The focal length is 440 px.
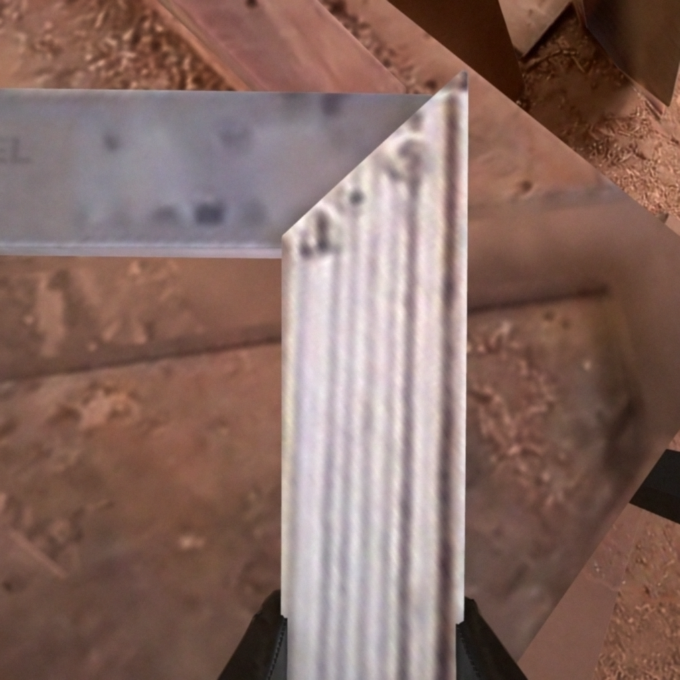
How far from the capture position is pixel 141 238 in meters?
0.093

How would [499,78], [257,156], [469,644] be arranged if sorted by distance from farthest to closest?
[499,78]
[257,156]
[469,644]

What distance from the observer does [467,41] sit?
32.24 inches

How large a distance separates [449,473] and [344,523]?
0.070 feet

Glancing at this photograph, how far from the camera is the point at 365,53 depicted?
6.26 inches

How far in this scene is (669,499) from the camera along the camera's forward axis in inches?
14.45

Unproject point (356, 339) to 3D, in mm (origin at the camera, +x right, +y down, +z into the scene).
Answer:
(3, 0, 84)

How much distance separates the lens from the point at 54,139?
0.096m

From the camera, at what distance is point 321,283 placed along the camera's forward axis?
0.085 metres

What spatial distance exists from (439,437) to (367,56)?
14.3 cm

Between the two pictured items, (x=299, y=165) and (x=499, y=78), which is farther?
(x=499, y=78)

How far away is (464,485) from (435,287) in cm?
3.7

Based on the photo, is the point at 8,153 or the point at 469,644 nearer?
the point at 469,644

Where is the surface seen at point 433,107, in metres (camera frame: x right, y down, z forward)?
(0.018, -0.046, 0.087)

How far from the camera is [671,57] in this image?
78.3 centimetres

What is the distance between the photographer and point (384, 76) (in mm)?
159

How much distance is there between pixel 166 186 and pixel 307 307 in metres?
0.042

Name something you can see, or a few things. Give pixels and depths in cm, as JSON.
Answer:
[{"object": "steel try square", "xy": [354, 561], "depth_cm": 8.1}]
